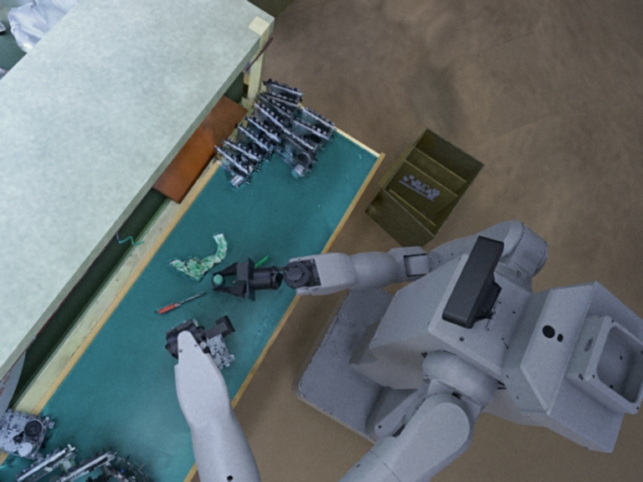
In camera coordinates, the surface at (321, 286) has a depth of 1.30 m.
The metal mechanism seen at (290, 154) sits 1.48 m from the camera.
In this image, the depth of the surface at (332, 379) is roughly 1.85 m.
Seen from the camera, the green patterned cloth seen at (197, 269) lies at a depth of 1.36 m.
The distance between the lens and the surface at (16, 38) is 1.44 m.
